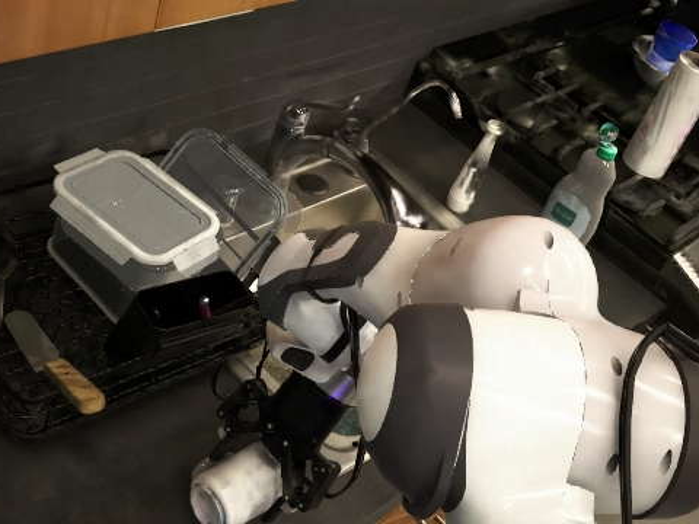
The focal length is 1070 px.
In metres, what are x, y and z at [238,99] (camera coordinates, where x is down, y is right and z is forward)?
(-0.248, -0.170, 1.626)

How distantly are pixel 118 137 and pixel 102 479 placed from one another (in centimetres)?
51.5

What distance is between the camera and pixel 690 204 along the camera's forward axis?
6.275 ft

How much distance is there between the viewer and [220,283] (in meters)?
1.263

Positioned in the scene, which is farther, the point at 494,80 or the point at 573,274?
the point at 494,80

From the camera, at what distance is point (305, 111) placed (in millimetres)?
1512

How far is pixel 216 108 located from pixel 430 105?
502mm

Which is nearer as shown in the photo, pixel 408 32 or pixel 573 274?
pixel 573 274

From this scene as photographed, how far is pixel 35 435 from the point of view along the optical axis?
1.132 m

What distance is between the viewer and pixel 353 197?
1.742 m

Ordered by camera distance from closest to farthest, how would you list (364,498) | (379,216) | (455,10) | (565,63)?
(364,498) → (379,216) → (455,10) → (565,63)

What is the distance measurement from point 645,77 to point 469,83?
0.370m

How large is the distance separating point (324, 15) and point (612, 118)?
648mm

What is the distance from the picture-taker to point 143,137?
1.518 metres

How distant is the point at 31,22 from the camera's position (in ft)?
2.687

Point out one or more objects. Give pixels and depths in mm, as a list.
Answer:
- paper towel roll (686, 89): 1732 mm
- dish soap bottle (593, 185): 1647 mm

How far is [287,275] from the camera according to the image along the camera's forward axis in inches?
36.73

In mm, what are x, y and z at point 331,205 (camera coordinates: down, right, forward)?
(-90, -29, 1706)
